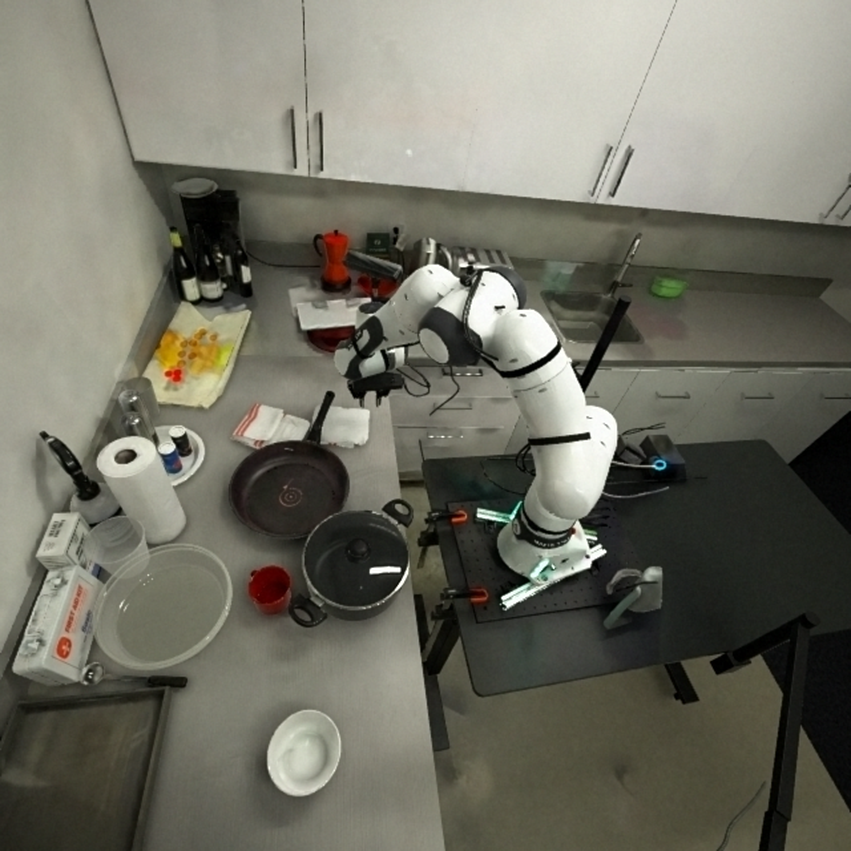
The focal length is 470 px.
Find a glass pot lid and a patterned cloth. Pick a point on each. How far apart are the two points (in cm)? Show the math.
Glass pot lid: pixel (345, 561), depth ≈ 105.5 cm
Patterned cloth: pixel (184, 357), depth ≈ 157.6 cm
Difference across the image ≈ 83.0 cm
Depth difference = 157.6 - 105.5 = 52.1 cm
Total distance = sqrt(difference across the image^2 + depth difference^2) = sqrt(83.0^2 + 52.1^2) = 98.0 cm
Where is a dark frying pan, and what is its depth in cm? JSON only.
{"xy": [273, 504], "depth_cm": 126.6}
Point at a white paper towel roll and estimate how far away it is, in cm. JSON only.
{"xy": [137, 470], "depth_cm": 96.4}
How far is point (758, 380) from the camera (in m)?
2.203
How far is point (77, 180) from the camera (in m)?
1.152
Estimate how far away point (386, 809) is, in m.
0.876
